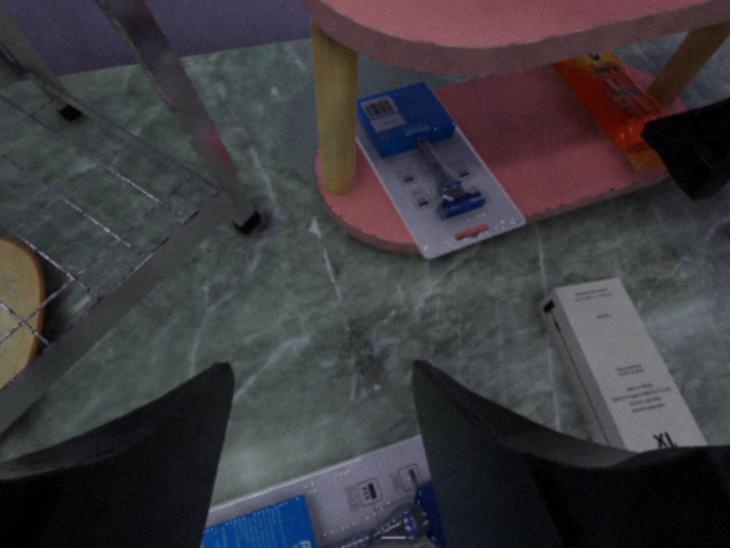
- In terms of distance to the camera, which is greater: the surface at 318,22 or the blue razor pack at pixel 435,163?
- the blue razor pack at pixel 435,163
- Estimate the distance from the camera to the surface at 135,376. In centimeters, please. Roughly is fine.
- 30 centimetres
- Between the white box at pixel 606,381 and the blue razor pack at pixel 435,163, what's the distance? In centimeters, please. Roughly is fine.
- 22 centimetres
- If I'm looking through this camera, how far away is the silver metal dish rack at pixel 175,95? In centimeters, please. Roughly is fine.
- 25 centimetres
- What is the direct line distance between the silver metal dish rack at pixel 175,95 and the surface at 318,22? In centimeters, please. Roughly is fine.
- 10 centimetres
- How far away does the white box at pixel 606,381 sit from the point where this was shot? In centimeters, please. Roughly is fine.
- 28 centimetres
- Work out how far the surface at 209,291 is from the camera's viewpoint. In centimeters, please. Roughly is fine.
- 34 centimetres
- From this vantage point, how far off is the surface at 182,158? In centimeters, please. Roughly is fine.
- 42 centimetres
